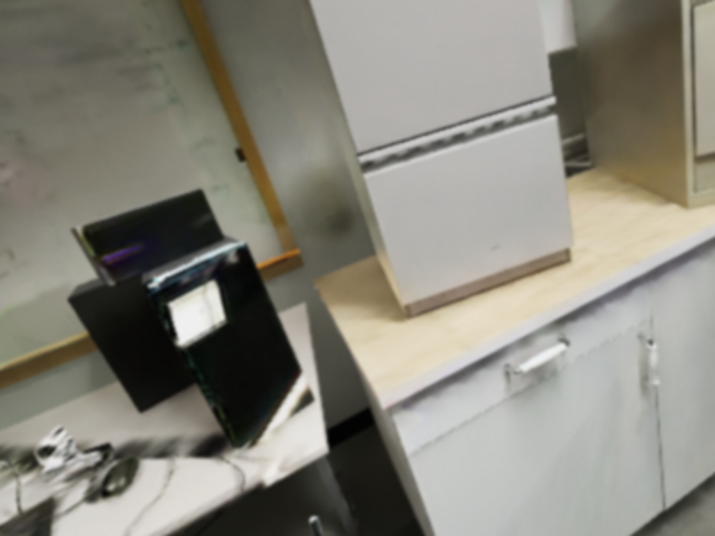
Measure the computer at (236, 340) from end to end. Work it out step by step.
True span ≈ 41.0 cm
Edges: (189, 255), (282, 423)
Apparent span = √((282 − 189)² + (423 − 255)²) = 192 px
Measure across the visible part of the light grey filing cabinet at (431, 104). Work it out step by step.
True span ≈ 42.1 cm
Edges: (334, 121), (550, 84)
Apparent span = √((550 − 334)² + (121 − 84)²) = 219 px
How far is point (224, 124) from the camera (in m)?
1.255
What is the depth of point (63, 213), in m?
1.137
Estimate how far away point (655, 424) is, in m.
0.901
